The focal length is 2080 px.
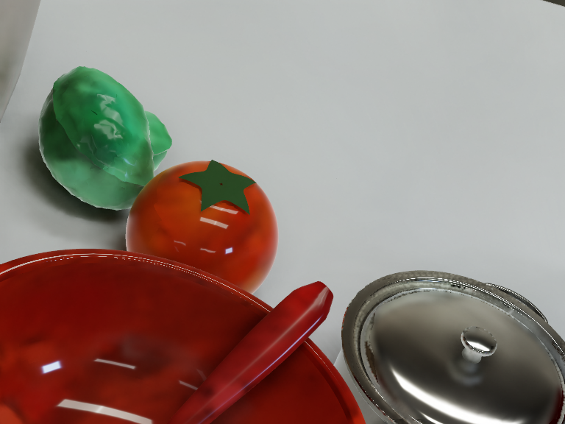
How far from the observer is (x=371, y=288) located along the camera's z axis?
0.802 metres

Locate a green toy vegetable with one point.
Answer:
(107, 171)

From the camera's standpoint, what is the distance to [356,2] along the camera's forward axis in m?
1.030

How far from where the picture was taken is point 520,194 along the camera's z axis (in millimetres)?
954

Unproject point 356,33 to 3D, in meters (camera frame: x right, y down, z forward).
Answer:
(0.036, -0.086, 1.010)

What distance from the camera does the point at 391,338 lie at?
780 millimetres

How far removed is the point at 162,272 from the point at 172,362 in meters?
0.035

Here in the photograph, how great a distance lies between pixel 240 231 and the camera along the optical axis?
807mm

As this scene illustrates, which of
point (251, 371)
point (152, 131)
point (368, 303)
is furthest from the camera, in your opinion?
point (152, 131)

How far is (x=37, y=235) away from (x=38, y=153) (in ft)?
0.165

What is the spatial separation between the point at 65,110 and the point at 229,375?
0.514 feet

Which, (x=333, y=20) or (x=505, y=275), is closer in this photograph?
(x=505, y=275)

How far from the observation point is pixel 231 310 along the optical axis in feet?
2.479

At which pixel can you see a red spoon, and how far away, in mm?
[308, 302], 745 mm

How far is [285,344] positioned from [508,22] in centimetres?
37.1

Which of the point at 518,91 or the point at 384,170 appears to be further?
the point at 518,91

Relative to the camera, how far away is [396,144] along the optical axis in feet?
3.124

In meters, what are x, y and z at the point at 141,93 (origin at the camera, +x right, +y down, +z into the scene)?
(-0.062, -0.052, 0.921)

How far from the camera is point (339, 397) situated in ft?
2.403
